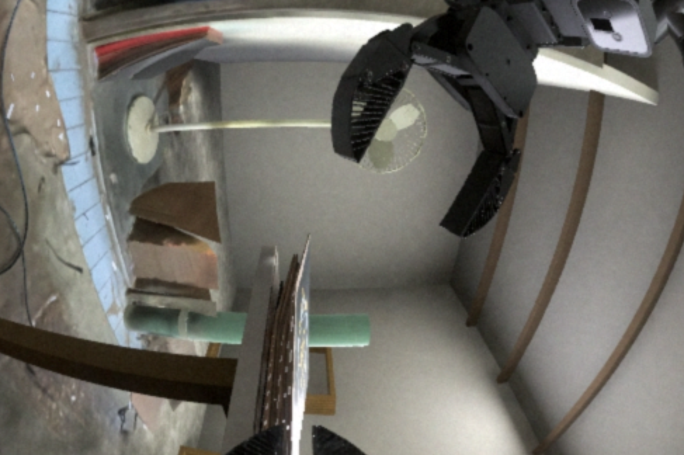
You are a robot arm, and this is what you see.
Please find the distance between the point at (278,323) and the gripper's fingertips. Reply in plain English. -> Close to 6.0 inches.
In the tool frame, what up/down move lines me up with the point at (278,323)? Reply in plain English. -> The up/down offset of the point at (278,323) from the tool axis, in gripper coordinates, is 1.4 inches up.
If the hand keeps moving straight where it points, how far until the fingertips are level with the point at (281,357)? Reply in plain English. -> 4.2 inches forward.
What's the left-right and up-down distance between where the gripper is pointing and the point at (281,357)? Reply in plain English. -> The move is 0.6 inches to the left and 0.6 inches up.
